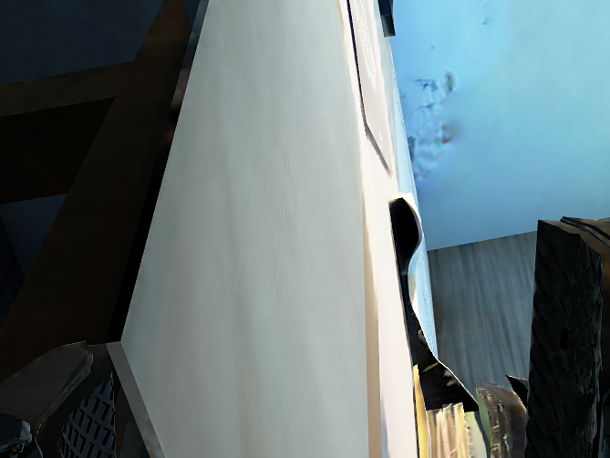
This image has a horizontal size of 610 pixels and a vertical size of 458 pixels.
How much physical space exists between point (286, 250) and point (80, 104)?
249 millimetres

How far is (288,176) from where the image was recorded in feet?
1.223

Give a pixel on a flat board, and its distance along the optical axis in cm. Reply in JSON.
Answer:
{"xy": [246, 377], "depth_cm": 25.5}

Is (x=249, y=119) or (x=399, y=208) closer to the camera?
(x=249, y=119)

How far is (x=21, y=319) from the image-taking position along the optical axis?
379 millimetres

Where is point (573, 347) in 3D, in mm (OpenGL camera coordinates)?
(27, -12, -108)

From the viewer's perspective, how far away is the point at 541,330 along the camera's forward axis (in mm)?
114

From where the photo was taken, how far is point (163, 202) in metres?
0.203

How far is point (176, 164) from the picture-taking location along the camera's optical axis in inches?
8.55

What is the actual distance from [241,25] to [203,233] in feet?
0.350

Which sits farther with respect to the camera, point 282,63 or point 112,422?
point 282,63

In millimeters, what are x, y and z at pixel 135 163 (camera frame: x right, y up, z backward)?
(-75, 29, -475)

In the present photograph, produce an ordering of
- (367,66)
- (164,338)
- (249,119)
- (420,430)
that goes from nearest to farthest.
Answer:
(164,338), (249,119), (420,430), (367,66)

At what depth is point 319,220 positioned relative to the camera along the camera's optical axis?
0.444 metres

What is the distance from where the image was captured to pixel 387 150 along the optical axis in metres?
1.137

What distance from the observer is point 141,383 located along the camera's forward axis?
0.174m

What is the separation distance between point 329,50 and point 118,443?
1.189 ft

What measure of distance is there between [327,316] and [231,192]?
0.541ft
